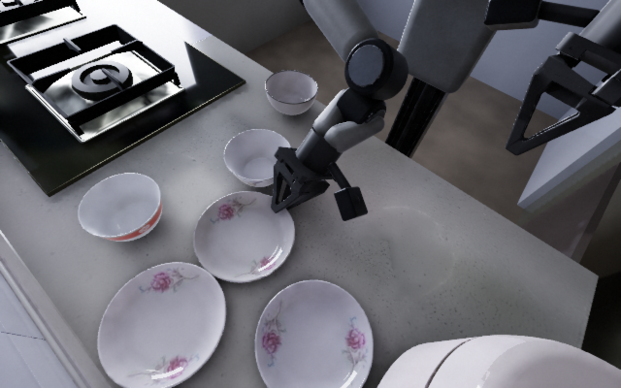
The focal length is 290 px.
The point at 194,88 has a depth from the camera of 0.639 meters.
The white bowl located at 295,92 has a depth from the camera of 0.655 meters.
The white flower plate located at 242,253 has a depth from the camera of 0.445 meters.
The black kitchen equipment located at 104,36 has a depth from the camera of 0.636 meters.
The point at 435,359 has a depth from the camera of 0.263 meters.
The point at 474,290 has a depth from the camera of 0.452 meters.
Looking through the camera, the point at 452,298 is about 0.443 meters away.
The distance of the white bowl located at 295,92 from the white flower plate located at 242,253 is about 0.390 meters.
